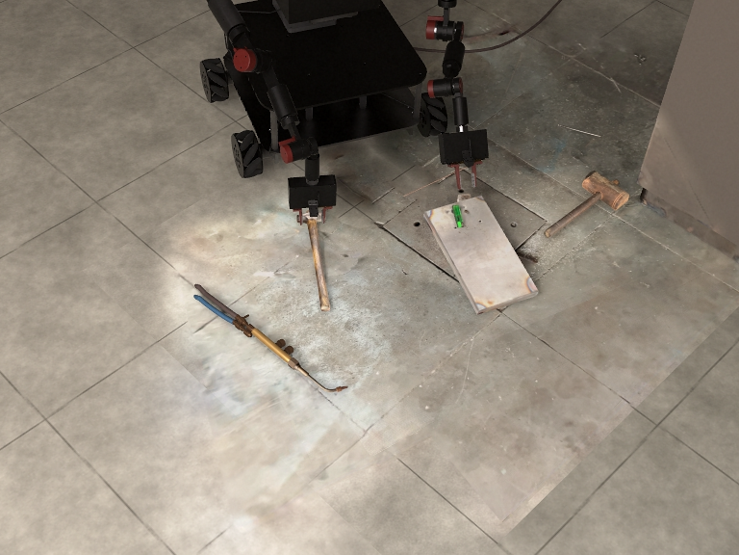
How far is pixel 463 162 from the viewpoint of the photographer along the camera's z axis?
3.037 meters

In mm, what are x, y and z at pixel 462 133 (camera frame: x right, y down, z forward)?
(277, -429, 3018)

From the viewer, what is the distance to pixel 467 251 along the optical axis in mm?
3068

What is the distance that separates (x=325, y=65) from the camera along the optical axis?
3218 millimetres

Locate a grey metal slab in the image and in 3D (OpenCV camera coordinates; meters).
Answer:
(494, 284), at (0.370, 0.021, 3.007)

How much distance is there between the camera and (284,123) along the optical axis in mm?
2855

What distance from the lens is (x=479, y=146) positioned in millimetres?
3037

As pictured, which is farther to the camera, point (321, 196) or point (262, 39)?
point (262, 39)

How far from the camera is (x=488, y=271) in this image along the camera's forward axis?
9.950ft

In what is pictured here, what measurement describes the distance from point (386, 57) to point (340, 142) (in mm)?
313

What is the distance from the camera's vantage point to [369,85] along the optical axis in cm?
315.8

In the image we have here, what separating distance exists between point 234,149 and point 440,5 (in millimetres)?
798

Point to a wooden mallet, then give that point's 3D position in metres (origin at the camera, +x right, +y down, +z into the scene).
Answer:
(608, 189), at (0.770, -0.284, 3.259)

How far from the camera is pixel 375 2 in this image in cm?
310.4

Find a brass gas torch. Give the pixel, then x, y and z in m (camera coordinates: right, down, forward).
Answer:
[254,330], at (-0.325, 0.151, 2.861)

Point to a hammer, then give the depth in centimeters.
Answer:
[318,261], 305.6 centimeters

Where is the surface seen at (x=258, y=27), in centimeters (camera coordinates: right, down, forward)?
(-36.7, -82.4, 333.9)

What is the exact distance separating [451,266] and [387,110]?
0.628 metres

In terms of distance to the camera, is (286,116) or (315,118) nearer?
(286,116)

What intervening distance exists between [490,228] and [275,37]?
947 millimetres

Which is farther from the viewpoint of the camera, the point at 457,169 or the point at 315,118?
the point at 315,118
